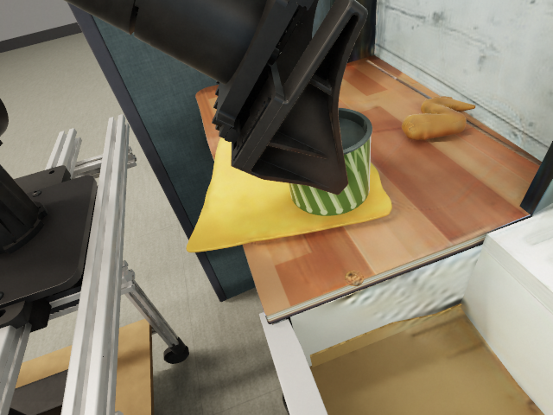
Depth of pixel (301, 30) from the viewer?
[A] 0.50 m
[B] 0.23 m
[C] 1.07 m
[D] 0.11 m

[B]

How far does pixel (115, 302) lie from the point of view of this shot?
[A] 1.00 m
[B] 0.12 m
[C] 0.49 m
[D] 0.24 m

[D]

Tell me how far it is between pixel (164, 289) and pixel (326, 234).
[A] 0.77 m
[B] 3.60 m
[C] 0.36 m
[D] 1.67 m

[A]

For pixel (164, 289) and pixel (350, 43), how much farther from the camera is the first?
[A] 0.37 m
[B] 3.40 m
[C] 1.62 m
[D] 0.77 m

[D]

